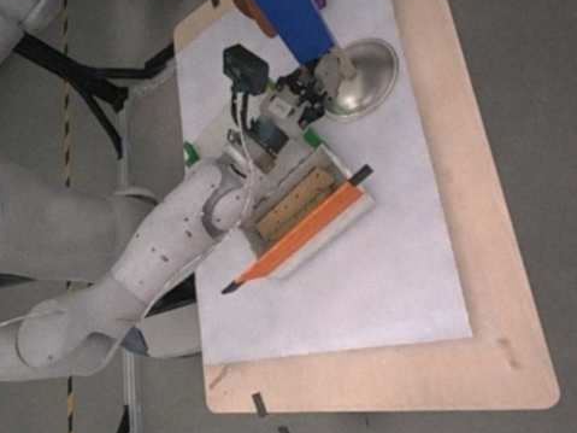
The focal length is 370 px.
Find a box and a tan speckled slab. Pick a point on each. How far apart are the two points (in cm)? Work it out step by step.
Box: at (298, 246), depth ≈ 59.7 cm
Tan speckled slab: at (321, 180), depth ≈ 65.0 cm
Difference across the image ≈ 12.8 cm
Depth difference = 65.0 - 59.7 = 5.3 cm
Straight-line distance = √(difference across the image² + depth difference²) = √(12.8² + 5.3²) = 13.9 cm
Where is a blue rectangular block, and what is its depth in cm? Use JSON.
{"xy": [287, 21], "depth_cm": 42.9}
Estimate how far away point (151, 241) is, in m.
0.522
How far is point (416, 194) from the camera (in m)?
0.587
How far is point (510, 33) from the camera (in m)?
1.096
